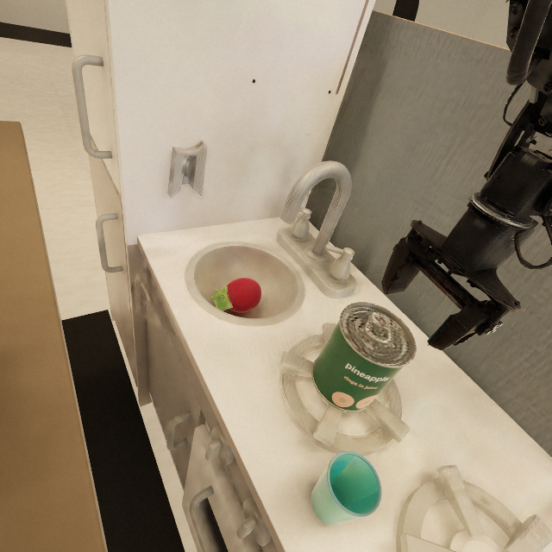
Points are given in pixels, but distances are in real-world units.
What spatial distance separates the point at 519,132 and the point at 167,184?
36.7cm

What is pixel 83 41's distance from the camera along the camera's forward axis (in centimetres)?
41.2

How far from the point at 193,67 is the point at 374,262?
0.390m

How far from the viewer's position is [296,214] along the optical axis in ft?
1.256

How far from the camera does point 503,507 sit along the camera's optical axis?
281mm

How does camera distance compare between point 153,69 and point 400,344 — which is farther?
point 153,69

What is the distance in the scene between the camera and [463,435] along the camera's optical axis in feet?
1.102

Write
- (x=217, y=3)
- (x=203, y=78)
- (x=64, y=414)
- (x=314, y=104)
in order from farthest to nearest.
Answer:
1. (x=314, y=104)
2. (x=203, y=78)
3. (x=217, y=3)
4. (x=64, y=414)

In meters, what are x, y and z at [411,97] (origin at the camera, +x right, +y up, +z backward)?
(0.182, 0.238, -0.431)

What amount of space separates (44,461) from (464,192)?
0.471 meters

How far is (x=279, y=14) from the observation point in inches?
13.97

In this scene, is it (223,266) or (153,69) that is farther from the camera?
(223,266)

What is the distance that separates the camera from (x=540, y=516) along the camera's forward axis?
0.294 meters

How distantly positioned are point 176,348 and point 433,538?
330 millimetres

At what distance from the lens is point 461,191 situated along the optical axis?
406 millimetres

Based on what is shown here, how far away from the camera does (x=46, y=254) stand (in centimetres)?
25.9

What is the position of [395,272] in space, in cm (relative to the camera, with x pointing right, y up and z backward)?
(10.3, 0.3, -27.9)

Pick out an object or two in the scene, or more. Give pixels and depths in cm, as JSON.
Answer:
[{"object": "teal cup", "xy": [354, 498], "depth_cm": 25.1}, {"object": "spout", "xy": [324, 166], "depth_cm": 36.2}, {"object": "tap handle", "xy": [342, 266], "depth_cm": 44.0}]
